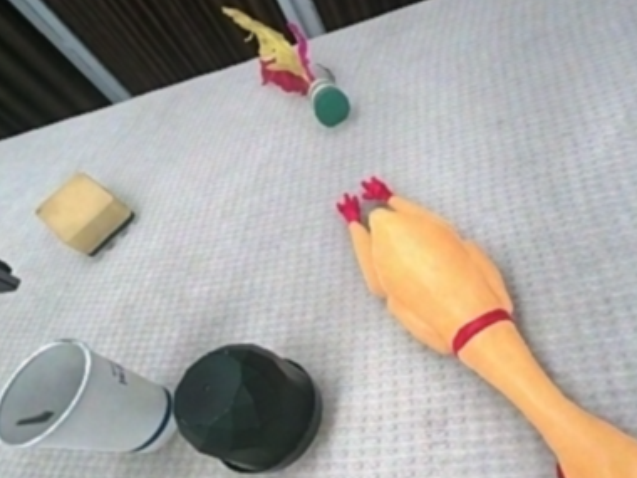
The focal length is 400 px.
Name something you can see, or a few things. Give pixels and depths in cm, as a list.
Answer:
- orange rubber chicken [406, 240]: 25.8 cm
- dark green cup [227, 408]: 22.6 cm
- black lid [304, 445]: 25.1 cm
- feather shuttlecock [295, 71]: 53.5 cm
- white paper cup [54, 393]: 32.4 cm
- yellow sponge [88, 215]: 53.8 cm

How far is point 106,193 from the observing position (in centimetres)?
55.2

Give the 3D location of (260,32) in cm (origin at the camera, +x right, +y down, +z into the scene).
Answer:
(-4.5, -21.9, 56.0)

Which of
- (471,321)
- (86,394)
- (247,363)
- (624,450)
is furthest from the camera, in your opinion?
(86,394)

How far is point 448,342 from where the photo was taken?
23.9cm

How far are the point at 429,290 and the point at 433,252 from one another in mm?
25

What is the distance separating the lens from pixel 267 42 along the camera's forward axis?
21.80 inches

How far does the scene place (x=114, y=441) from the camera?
0.295 meters

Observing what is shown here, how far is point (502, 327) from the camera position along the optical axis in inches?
8.44

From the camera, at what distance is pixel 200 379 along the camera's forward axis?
24.9 centimetres

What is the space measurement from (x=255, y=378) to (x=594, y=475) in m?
0.191

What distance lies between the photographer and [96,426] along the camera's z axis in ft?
0.919

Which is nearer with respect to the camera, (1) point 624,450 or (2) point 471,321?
(1) point 624,450

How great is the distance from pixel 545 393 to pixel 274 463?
0.179 metres

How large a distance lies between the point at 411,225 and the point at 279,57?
353 millimetres

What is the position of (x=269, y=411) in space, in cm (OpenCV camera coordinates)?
(-2.5, 10.6, 23.2)

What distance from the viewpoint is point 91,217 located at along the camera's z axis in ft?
1.748

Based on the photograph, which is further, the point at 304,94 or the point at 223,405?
the point at 304,94
